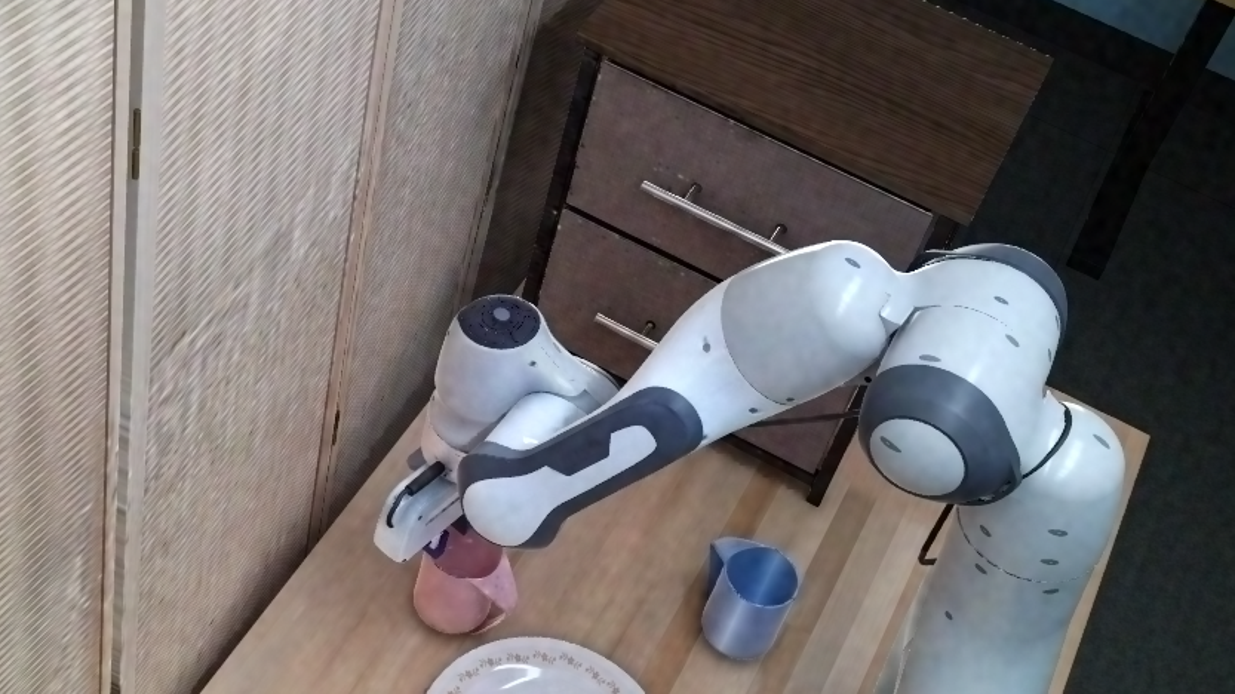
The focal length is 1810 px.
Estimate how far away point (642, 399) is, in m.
1.37
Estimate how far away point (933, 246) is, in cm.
177.0
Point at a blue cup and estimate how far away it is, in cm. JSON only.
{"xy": [733, 611], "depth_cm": 184.5}
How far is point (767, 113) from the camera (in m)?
1.78
